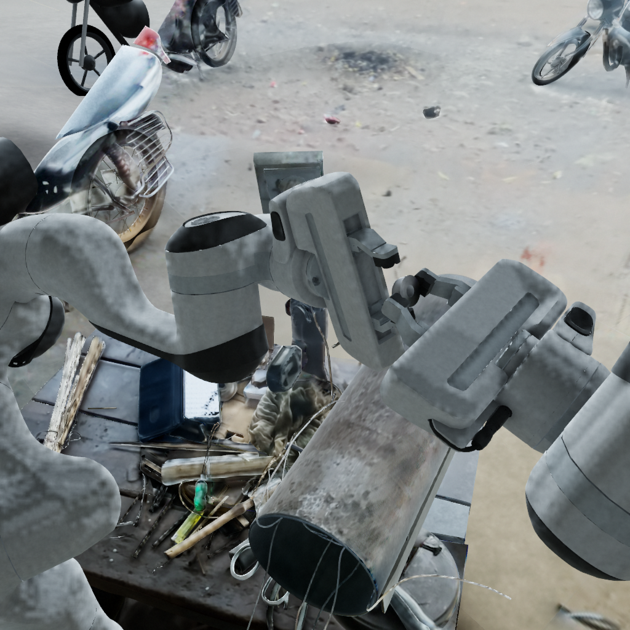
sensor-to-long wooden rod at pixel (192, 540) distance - 42.5 in
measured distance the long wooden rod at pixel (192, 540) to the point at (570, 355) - 30.6 in
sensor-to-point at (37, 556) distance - 28.1 in
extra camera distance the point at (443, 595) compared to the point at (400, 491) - 13.0 in
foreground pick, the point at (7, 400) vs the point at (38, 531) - the point at (38, 531)
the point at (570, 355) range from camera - 20.0 in
